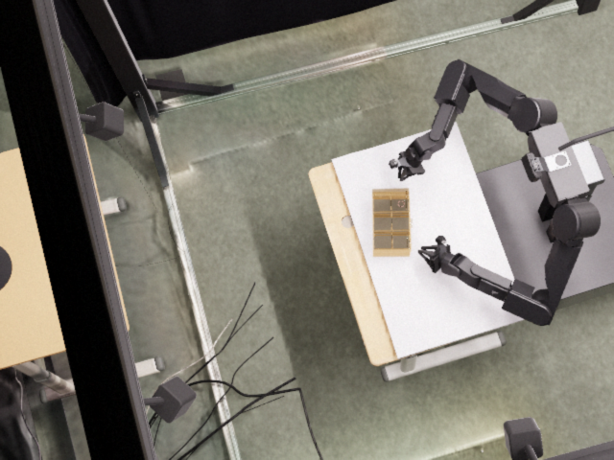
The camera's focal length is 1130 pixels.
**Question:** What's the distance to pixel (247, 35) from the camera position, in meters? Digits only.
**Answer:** 5.02

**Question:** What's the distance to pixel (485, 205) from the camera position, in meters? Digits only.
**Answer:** 4.25

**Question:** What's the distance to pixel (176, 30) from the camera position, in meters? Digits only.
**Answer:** 4.77

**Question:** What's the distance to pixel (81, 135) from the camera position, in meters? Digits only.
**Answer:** 2.80

